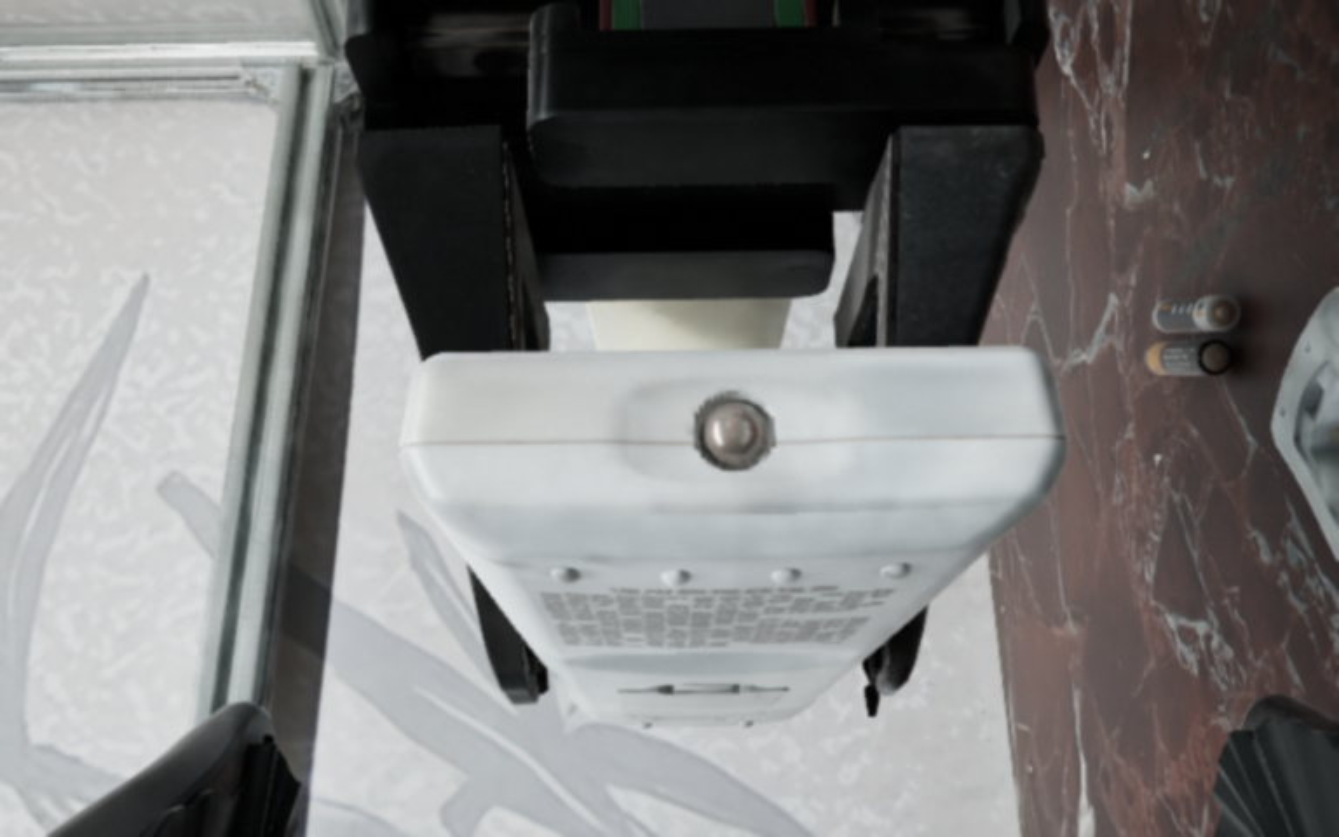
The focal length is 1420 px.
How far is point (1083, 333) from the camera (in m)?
0.551
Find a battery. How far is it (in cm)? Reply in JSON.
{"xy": [1216, 353], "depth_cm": 40.6}
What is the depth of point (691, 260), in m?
0.241
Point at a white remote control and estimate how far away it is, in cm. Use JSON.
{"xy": [560, 501], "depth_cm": 10.2}
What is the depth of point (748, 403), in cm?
10.6
